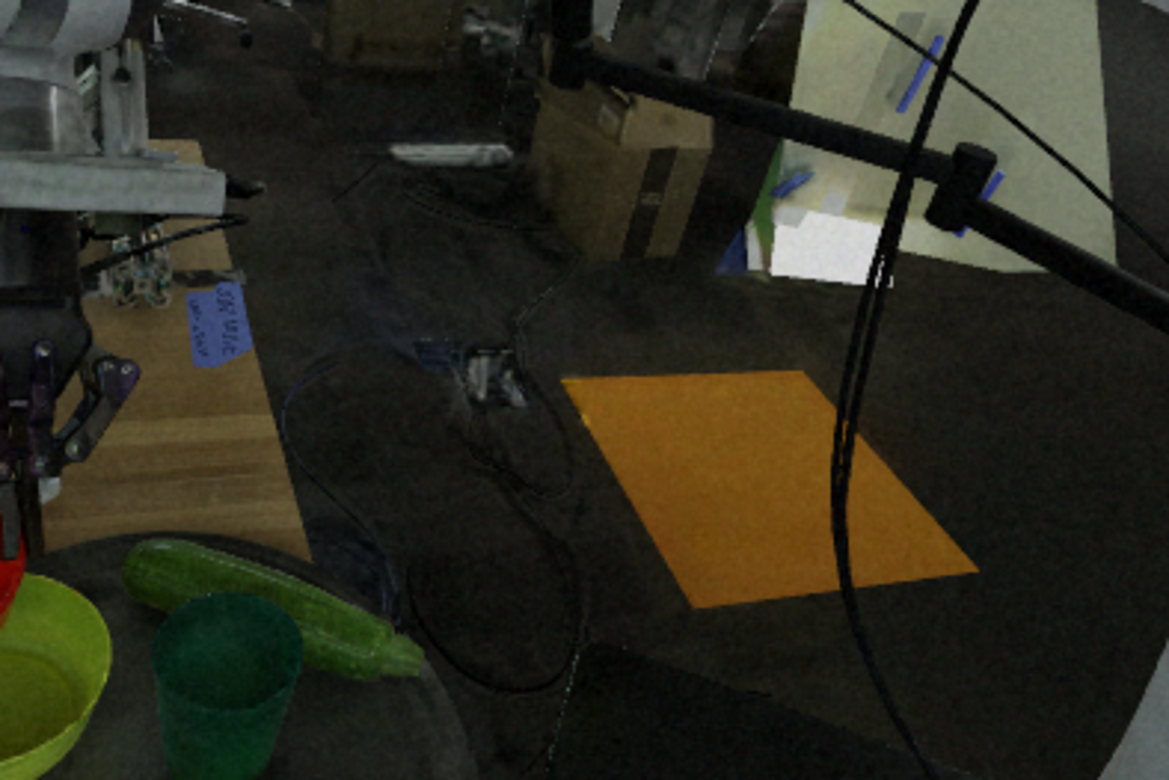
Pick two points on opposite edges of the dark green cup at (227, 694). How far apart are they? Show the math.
Actual size: about 6.9 cm
Edges: (151, 669), (284, 714)
Apparent size = sqrt((284 - 151)^2 + (714 - 669)^2) = 140 px
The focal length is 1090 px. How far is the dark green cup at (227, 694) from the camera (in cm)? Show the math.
Distance from the camera = focal length * actual size / apparent size = 1090 * 6.9 / 140 = 53.7 cm
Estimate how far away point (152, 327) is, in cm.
89.7
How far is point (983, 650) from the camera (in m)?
1.837
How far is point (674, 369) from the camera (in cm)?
238.2
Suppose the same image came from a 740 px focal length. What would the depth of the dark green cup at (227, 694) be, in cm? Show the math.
Distance from the camera = focal length * actual size / apparent size = 740 * 6.9 / 140 = 36.5 cm
